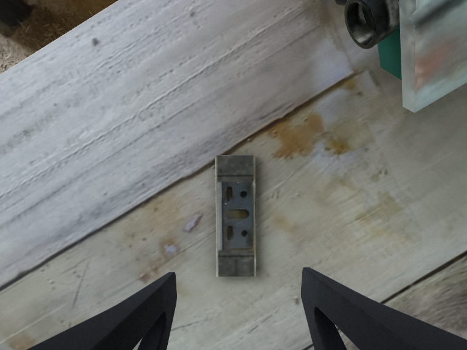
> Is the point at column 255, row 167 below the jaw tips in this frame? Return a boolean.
false
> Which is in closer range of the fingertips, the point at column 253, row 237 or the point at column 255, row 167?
the point at column 253, row 237
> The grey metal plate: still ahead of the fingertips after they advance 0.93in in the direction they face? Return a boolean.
true
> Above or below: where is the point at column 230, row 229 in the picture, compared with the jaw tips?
above
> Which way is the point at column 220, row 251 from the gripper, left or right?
left
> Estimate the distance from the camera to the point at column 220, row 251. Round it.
6in
